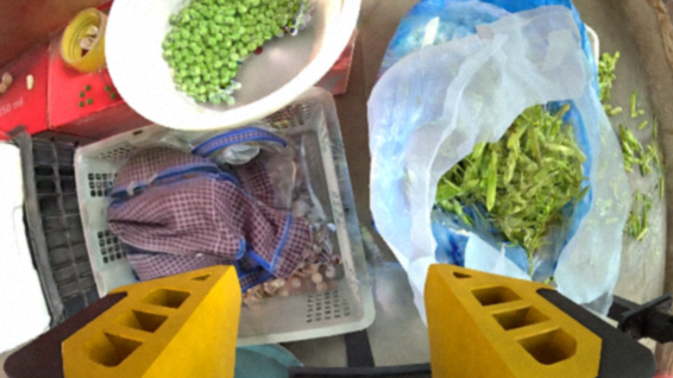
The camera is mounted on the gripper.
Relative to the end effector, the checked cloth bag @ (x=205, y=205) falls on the left.
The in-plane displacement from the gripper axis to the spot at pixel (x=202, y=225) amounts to 171mm left and 166mm down.
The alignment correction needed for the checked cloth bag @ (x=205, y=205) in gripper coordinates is 163mm left and 138mm down.
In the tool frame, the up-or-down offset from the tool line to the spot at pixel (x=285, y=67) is 20mm up.
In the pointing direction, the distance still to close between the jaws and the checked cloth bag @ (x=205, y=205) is 250mm.
